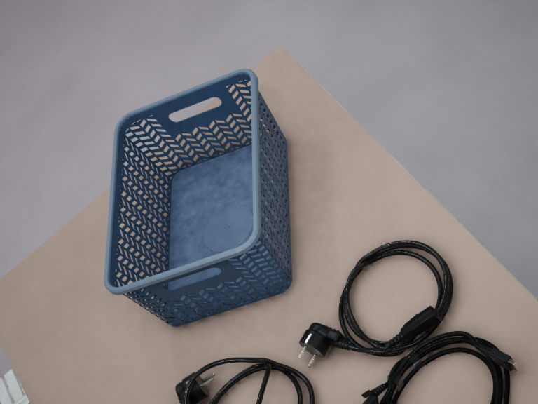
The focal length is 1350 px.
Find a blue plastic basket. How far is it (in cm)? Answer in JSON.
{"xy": [208, 249], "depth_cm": 184.9}
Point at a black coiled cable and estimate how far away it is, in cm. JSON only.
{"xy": [429, 317], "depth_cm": 156.0}
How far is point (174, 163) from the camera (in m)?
1.954
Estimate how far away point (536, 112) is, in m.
2.923
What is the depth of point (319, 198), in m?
1.809
